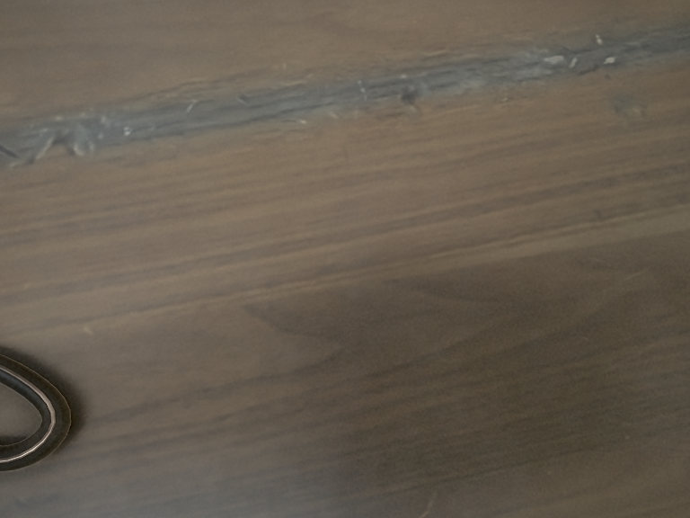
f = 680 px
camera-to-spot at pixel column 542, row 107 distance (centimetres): 29
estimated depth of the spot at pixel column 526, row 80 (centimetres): 29
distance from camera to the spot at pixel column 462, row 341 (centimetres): 26
